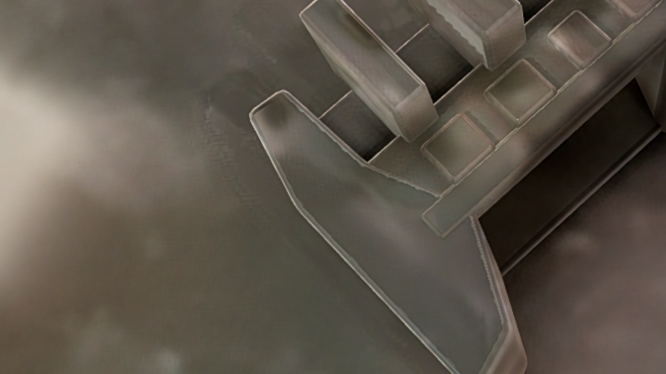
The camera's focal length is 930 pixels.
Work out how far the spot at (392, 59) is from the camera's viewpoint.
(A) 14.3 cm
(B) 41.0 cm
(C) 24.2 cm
A
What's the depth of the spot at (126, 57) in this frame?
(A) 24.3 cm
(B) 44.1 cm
A
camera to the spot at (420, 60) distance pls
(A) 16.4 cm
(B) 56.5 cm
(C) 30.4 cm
A
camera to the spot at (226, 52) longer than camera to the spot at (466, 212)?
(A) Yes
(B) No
A
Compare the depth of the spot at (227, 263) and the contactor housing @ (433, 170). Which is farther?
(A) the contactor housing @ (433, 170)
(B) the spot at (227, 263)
B
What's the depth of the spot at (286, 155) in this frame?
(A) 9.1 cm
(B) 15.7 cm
B
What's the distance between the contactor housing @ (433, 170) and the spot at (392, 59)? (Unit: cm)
2.0 cm
